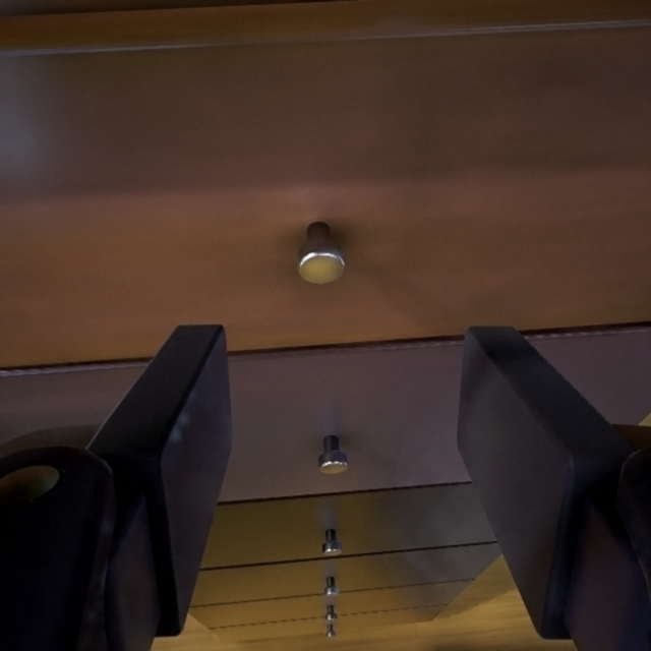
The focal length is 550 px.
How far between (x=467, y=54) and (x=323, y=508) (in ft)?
1.069

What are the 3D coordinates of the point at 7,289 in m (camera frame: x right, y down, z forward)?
(-0.103, -0.012, 0.179)

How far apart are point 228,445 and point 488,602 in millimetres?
1131

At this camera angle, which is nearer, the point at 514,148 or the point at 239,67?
the point at 239,67

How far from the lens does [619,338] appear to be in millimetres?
235

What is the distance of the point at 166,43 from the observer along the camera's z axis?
4.75 inches

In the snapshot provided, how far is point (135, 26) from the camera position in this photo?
0.404 ft

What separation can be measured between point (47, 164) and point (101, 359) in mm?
93

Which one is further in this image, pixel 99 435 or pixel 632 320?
pixel 632 320

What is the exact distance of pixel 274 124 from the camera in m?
0.138

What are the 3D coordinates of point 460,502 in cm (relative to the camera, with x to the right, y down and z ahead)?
(9.9, 13.1, 40.7)

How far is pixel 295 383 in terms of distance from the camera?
9.58 inches

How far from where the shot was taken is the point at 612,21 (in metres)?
0.125

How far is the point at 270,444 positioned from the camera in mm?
293

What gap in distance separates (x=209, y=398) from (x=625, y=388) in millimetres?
261

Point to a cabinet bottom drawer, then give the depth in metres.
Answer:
(397, 617), 0.873 metres

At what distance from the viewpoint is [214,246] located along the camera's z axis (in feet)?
0.561

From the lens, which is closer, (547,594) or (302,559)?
(547,594)
